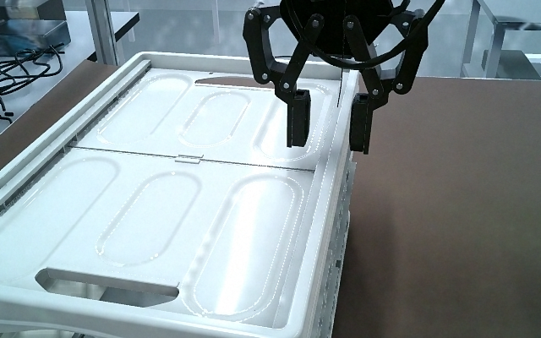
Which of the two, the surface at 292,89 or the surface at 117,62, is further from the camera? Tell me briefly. Farther: the surface at 117,62
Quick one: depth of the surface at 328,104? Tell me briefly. It's about 23.7 inches away.
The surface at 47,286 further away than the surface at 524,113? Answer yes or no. No.
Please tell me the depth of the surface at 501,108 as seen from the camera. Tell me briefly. 41.4 inches, roughly.
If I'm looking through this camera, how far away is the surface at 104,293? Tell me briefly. It's about 25.3 inches away.
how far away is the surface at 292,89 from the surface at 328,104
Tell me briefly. I get 6.8 inches.
